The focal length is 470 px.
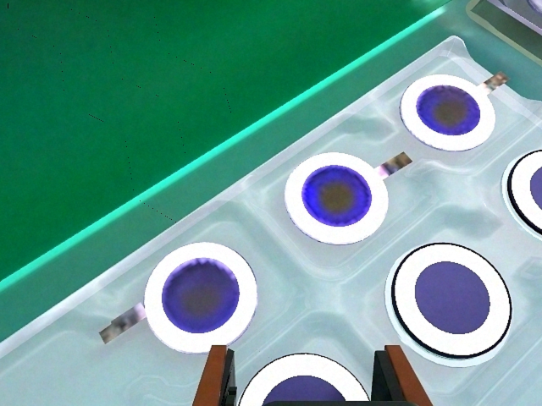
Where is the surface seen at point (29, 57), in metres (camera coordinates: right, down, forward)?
(-0.127, -0.076, 0.249)

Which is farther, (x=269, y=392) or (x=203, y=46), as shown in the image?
(x=203, y=46)

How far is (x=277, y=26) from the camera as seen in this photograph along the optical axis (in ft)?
0.85

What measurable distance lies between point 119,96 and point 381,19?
0.482 ft

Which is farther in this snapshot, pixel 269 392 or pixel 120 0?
pixel 120 0

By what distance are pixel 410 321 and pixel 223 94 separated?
14.0 centimetres

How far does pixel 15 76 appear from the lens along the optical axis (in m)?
0.24

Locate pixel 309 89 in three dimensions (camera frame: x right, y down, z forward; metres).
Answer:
(0.019, -0.057, 0.238)

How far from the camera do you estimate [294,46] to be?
0.828 feet

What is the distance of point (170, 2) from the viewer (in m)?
0.27

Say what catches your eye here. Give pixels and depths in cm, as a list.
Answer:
- white-rimmed purple disc [329,187]: 19.6 cm

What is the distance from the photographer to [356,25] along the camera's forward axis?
0.26 m

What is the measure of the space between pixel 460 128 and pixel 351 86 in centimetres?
5.9

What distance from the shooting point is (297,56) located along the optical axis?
24.9cm

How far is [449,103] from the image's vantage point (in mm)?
215

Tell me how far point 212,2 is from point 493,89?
0.16 meters

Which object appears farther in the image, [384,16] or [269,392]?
[384,16]

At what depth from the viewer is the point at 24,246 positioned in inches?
7.89
